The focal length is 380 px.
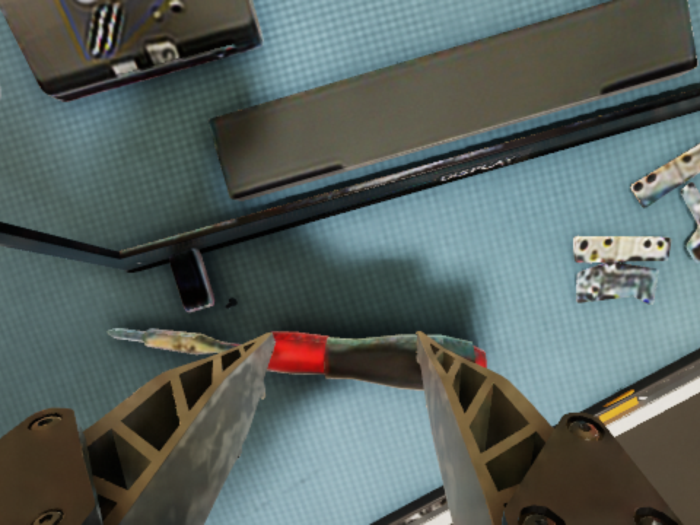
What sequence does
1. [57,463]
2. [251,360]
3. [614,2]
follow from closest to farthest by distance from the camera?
[57,463] < [251,360] < [614,2]

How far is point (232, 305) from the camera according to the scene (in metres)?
0.183

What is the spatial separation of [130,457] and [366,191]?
0.120 m

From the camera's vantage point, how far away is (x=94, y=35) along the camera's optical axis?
168mm

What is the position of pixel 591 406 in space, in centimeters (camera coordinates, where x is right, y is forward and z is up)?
(11.7, 17.8, -6.9)

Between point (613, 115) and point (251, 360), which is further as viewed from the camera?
point (613, 115)

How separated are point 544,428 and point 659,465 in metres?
0.160

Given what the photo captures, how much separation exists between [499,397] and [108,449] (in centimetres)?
8.1

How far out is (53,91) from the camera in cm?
17.4

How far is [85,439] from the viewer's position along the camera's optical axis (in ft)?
0.240

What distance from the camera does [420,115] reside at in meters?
0.161

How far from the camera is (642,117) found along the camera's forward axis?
15.6 centimetres

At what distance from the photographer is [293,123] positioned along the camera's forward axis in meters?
0.165

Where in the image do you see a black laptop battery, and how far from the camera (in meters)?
[441, 113], 0.161 meters

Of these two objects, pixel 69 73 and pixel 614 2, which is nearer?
pixel 614 2

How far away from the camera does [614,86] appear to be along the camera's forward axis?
0.155 meters

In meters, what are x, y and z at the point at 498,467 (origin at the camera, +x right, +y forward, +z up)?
(0.027, 0.068, -0.037)

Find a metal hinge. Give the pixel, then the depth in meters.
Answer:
(678, 174), 0.164 meters

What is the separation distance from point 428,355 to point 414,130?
100mm
